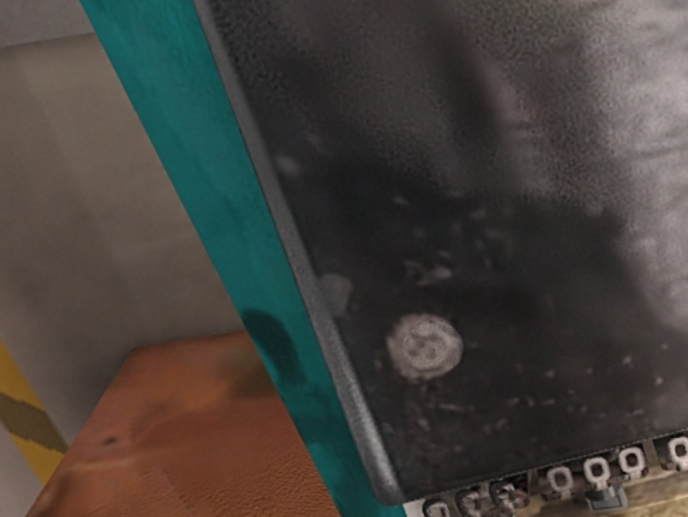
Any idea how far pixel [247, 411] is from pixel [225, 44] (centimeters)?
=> Looks like 77.0 cm.
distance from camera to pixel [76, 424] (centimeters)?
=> 110.2 cm from the camera.
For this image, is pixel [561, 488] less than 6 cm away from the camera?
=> No.
